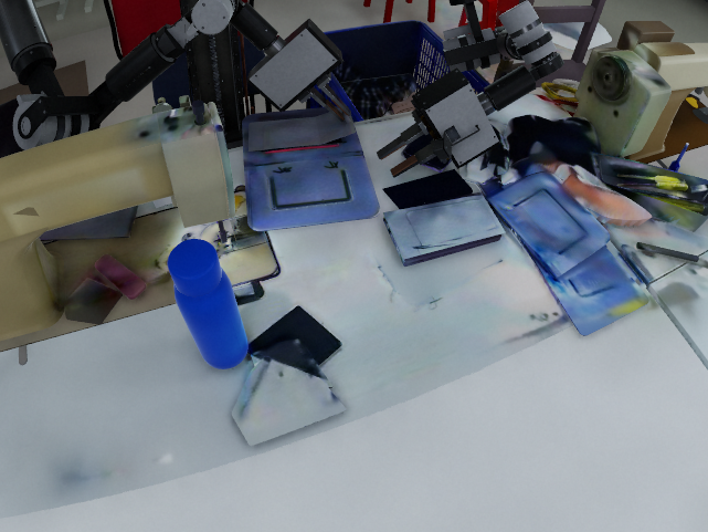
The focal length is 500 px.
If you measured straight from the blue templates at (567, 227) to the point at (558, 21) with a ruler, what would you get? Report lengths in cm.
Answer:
approx. 110.3 cm
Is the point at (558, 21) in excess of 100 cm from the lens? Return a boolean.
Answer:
true
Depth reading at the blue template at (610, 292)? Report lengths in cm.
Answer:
approx. 69.1 cm
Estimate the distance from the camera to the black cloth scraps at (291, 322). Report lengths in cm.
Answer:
approx. 64.7 cm
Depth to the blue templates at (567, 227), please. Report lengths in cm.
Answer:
approx. 75.4 cm
